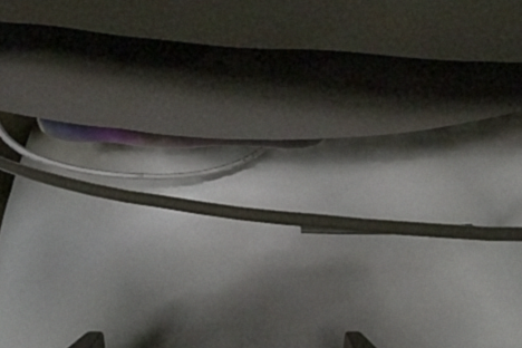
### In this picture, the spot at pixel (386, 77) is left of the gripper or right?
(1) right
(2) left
(1)

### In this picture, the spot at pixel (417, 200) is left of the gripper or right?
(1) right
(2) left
(1)

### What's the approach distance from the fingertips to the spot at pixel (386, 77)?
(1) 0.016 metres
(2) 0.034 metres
(2)

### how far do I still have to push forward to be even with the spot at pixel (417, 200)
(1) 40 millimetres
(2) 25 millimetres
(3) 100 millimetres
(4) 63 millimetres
(4)

